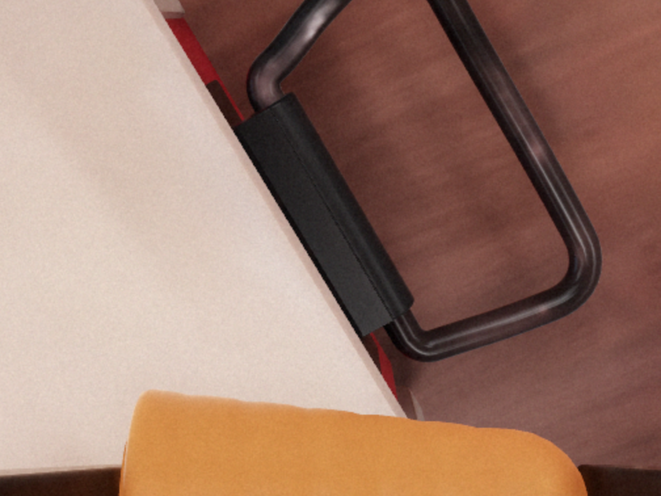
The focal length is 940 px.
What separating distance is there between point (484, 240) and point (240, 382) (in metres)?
0.121

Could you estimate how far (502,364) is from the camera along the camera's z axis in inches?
11.00

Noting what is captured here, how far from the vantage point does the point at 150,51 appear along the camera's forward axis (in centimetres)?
15.5

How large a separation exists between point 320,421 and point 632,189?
17.9 centimetres

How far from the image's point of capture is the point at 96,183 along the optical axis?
6.30 inches

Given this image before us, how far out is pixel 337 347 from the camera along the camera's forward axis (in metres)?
0.167

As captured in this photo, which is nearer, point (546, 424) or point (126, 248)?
point (126, 248)

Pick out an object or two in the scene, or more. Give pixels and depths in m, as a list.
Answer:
- drawer [366, 290]: 0.223 m

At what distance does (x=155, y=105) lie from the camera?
15.7 centimetres

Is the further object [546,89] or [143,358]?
[546,89]

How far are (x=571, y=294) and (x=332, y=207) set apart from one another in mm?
63

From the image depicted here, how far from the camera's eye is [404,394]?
0.880 ft

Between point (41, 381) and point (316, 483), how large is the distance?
0.080 m

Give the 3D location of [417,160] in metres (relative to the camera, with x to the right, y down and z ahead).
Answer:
(0.025, -0.025, 0.264)

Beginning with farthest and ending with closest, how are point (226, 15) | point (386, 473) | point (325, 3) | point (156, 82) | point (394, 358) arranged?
point (394, 358) > point (226, 15) > point (325, 3) > point (156, 82) > point (386, 473)

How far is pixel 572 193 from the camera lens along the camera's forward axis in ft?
0.743

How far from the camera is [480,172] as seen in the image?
265 millimetres

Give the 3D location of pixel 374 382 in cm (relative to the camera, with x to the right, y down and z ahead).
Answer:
(0.8, 2.4, 16.9)
